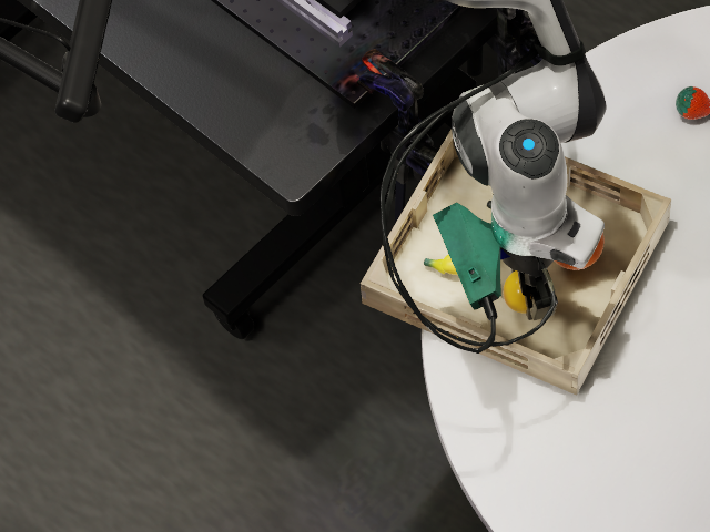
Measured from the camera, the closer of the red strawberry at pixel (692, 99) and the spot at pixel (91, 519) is the red strawberry at pixel (692, 99).
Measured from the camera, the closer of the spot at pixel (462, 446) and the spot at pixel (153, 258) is the spot at pixel (462, 446).
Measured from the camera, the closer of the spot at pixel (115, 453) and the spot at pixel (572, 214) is the spot at pixel (572, 214).
